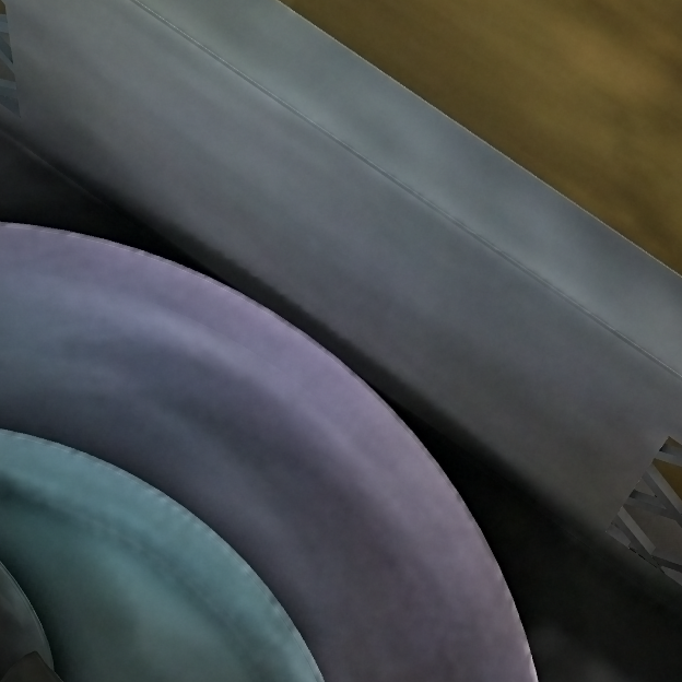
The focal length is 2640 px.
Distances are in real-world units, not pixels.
What distance separates point [282, 384] from point [47, 349]? Tell me briefly.
Answer:
Straight line: 5.2cm.
What distance separates point [433, 167] from point [612, 290]? Tell me briefly.
Answer:
Straight line: 3.8cm.
What distance separates point [587, 93] from point [354, 206]? Tell me briefly.
Answer:
Straight line: 12.9cm.
Figure out whether point [374, 105] or point [47, 349] is nearer the camera. Answer in a sentence.
Answer:
That's point [374, 105].
the depth at point [433, 167]? Answer in a sentence.
Answer:
I'd say 46.5cm.
Give me the depth of point [354, 206]. Tell me briefly.
Answer:
Roughly 48.8cm.
